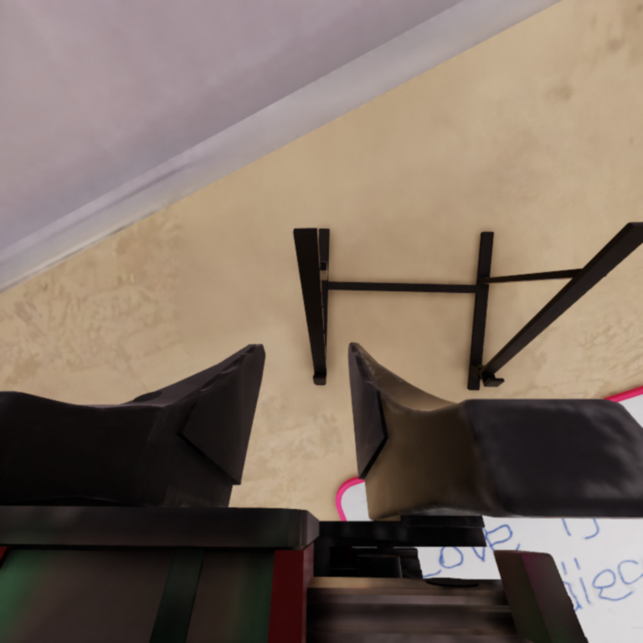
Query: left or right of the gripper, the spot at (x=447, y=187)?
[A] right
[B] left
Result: A
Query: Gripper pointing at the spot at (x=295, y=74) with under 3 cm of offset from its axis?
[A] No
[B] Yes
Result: A
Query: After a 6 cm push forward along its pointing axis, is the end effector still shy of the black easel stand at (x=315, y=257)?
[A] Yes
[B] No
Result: B
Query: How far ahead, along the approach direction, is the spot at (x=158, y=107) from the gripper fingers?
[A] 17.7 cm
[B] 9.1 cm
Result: A
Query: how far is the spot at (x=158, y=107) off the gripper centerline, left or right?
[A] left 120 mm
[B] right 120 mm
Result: A
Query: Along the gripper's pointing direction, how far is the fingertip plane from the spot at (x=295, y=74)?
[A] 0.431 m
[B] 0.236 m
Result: B
